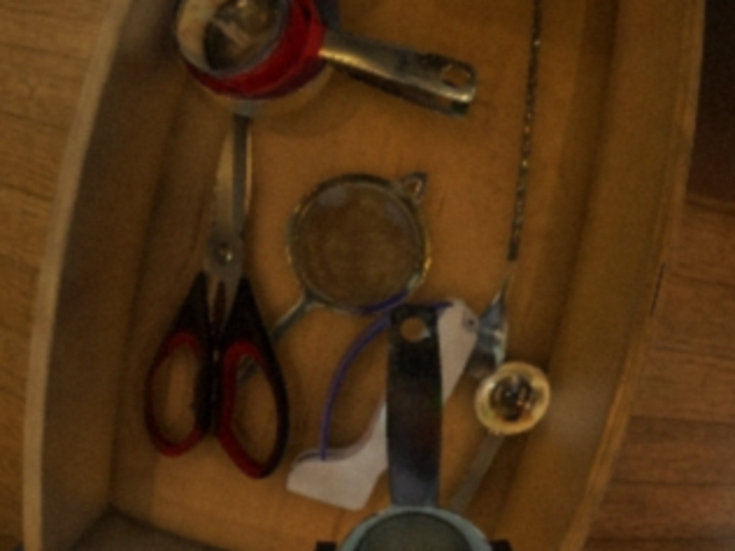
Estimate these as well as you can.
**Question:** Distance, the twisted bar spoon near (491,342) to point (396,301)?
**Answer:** 5.7 cm.

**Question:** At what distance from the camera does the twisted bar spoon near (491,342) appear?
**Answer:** 29.2 cm.

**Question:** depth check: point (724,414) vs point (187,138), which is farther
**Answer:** Point (724,414).

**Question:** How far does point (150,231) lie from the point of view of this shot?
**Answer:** 29.9 cm.

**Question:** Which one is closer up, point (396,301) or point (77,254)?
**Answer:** Point (77,254).

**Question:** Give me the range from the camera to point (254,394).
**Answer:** 30.7 cm.

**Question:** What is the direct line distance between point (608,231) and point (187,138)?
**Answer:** 23.5 cm.

